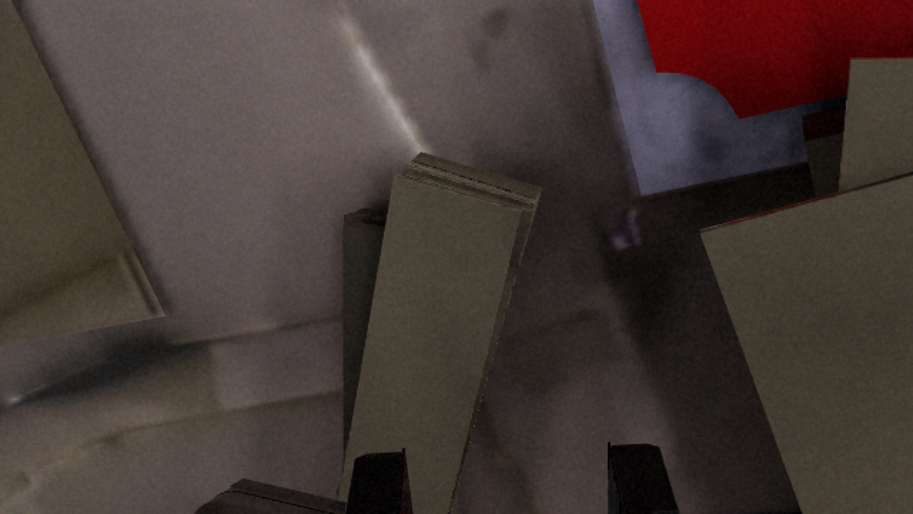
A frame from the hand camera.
where's point (171, 24) from the tool tip, lateral vertical and depth -> Left by 10.2cm, up by 2.7cm, forward by 18.7cm.
Does the TCP fall short of the grey strip near (422, 351) after 9cm along its heading? -> Yep.
Which way, and how far, should the hand shift sideways to be centered on point (689, 261)? -> Right by 6.5cm.
Where along the depth axis is point (156, 420), counting from the camera? -> 41.6cm.
Do I correct left or right to get aligned with the grey strip near (422, 351)? -> Left.
